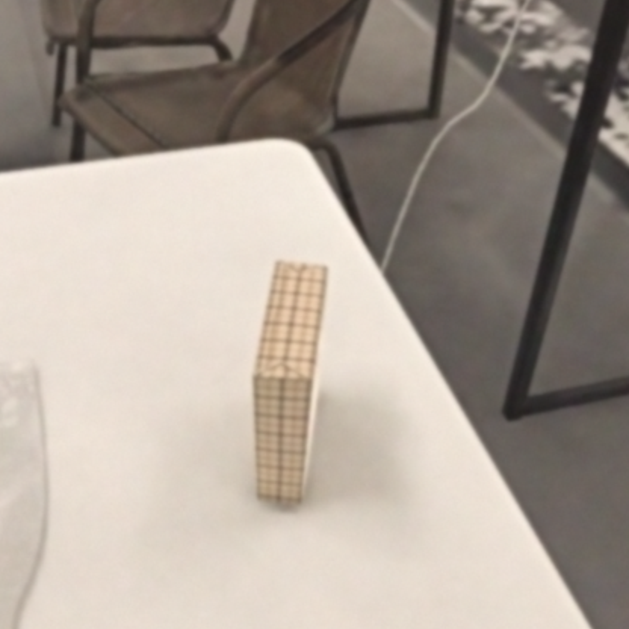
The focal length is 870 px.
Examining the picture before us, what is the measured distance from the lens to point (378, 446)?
0.542m

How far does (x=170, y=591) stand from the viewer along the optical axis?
45.6 cm

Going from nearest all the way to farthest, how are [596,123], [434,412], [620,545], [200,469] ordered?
[200,469]
[434,412]
[596,123]
[620,545]

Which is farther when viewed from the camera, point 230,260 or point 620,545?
point 620,545

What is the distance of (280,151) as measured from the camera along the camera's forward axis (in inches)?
32.87

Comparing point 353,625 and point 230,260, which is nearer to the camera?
point 353,625

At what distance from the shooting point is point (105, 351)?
607mm

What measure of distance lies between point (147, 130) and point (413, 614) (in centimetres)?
130.3

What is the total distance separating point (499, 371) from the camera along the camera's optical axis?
5.761 ft

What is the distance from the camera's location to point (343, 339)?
2.044 feet

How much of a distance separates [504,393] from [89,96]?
99.4 cm

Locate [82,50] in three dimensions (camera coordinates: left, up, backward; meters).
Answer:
(0.456, 0.516, -1.738)

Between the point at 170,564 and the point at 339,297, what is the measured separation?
26.3cm

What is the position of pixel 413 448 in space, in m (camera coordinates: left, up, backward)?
(-0.062, -0.084, -0.542)

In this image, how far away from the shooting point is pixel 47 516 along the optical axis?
493 mm

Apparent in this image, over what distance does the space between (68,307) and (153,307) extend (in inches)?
2.47

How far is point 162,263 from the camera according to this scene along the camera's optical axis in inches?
27.17

